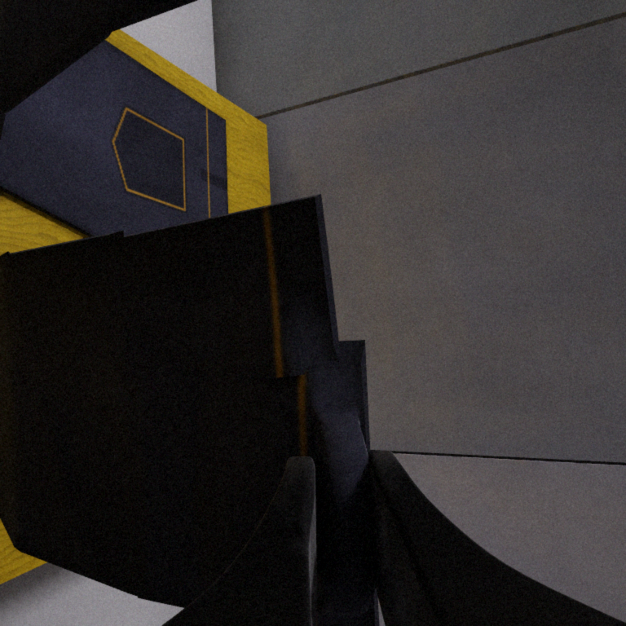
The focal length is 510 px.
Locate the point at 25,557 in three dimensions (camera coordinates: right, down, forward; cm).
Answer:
(-16.2, 13.8, 29.0)

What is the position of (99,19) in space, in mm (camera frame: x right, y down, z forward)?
(-74, -101, 176)

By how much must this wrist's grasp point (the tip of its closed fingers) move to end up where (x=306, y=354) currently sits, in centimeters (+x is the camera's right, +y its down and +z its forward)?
(-0.8, -2.8, 1.2)

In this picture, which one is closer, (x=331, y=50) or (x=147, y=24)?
(x=147, y=24)

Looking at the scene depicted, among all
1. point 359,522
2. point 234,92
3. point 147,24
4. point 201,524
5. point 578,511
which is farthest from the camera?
point 234,92

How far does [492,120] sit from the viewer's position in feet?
1.654

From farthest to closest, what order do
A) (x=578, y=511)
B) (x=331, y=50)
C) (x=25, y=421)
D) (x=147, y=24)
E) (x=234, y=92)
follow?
(x=234, y=92) → (x=331, y=50) → (x=147, y=24) → (x=578, y=511) → (x=25, y=421)

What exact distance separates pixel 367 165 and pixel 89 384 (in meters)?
0.450

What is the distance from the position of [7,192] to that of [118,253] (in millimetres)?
170

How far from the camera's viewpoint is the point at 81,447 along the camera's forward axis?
18.1 cm

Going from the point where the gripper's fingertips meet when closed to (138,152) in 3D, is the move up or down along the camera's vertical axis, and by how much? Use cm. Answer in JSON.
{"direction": "up", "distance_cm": 15.9}

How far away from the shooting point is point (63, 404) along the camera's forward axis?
18.8 centimetres

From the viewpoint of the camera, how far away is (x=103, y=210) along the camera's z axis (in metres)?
0.351

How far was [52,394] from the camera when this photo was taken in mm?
193

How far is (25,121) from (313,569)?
31.4 cm

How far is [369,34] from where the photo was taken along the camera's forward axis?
1.832 feet

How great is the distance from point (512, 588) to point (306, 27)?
643 millimetres

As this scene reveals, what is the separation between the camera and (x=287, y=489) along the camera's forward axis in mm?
95

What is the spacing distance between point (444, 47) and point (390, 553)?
0.545 meters

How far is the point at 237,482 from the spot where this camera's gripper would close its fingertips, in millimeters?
38

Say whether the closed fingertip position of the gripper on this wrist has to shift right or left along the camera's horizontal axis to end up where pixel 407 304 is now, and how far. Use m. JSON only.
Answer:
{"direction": "right", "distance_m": 0.096}

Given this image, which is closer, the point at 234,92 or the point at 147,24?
the point at 147,24

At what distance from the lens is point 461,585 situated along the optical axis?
0.216 feet

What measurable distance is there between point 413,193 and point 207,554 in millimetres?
461

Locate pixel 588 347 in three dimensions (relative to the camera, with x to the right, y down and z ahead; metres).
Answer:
(0.258, 0.032, 0.479)

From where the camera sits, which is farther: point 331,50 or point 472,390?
point 331,50

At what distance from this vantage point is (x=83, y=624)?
1.372 ft
